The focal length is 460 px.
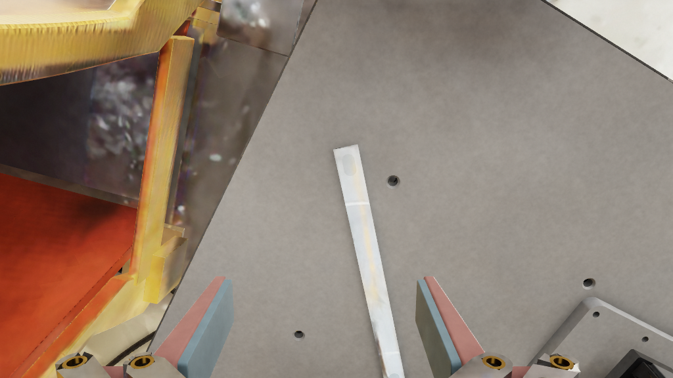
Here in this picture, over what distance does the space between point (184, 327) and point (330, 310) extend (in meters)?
0.314

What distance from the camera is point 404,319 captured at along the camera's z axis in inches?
18.03

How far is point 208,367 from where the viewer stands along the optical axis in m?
0.156

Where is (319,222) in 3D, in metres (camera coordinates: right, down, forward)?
(-0.016, 0.030, 0.422)

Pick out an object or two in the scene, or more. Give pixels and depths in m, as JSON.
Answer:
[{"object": "grey metal strip", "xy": [360, 238], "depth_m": 0.424}]

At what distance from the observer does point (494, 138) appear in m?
0.394

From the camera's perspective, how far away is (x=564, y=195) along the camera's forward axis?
1.351 feet

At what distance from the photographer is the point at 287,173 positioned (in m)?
0.406

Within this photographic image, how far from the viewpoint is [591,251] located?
1.414 feet

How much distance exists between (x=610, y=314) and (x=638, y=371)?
5.3 cm

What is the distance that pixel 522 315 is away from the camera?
45.5 centimetres

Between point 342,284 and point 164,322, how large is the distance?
0.184 meters

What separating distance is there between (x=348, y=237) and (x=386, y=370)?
156 millimetres

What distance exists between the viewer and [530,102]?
0.383m

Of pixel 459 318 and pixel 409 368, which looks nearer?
pixel 459 318

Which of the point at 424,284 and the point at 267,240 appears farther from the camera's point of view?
the point at 267,240

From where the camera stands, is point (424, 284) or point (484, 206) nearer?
point (424, 284)

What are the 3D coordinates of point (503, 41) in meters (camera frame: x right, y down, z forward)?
(0.133, -0.118, 0.367)
